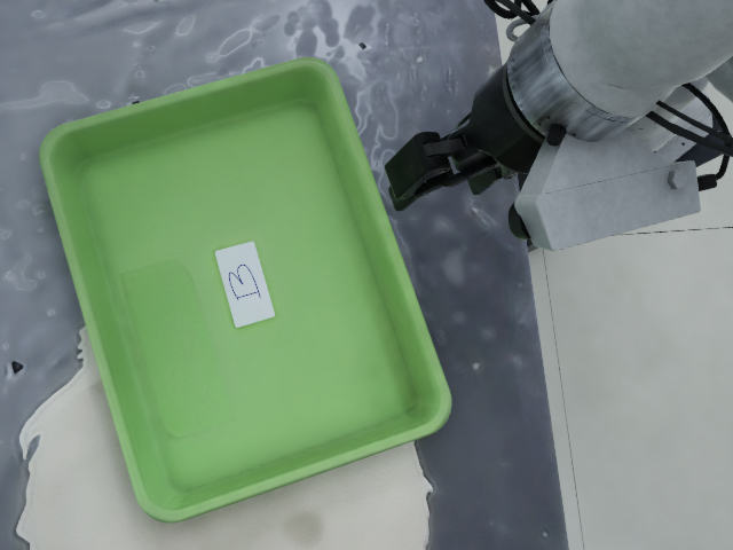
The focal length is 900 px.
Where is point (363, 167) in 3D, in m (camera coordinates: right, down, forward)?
(-0.003, -0.096, 0.807)

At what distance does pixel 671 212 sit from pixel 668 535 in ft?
3.618

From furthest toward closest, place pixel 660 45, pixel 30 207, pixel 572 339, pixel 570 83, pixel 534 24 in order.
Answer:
pixel 572 339, pixel 30 207, pixel 534 24, pixel 570 83, pixel 660 45

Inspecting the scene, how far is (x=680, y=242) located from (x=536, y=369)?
92.9 centimetres

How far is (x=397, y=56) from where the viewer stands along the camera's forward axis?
0.886 metres

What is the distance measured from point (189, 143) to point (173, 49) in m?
0.098

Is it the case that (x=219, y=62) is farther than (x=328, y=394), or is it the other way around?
(x=219, y=62)

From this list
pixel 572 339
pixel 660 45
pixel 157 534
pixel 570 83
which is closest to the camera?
pixel 660 45

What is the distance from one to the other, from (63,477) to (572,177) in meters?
0.503

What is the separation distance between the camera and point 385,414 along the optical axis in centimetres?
80.7

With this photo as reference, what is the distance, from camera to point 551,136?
1.788 feet

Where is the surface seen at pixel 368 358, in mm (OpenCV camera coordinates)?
(2, 75, 816)

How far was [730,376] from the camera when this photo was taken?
1602 mm

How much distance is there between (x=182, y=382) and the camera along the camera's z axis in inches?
31.35

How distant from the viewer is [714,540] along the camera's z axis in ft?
5.045

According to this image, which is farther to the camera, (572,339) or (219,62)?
(572,339)

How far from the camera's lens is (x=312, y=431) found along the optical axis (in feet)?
2.617

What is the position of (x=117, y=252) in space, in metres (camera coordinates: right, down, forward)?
(-0.226, -0.020, 0.815)

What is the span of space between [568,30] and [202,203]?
0.423 m

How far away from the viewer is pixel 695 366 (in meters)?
1.601

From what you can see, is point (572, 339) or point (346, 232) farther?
point (572, 339)

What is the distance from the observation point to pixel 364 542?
785 millimetres

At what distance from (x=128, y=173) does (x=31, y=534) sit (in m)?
0.328
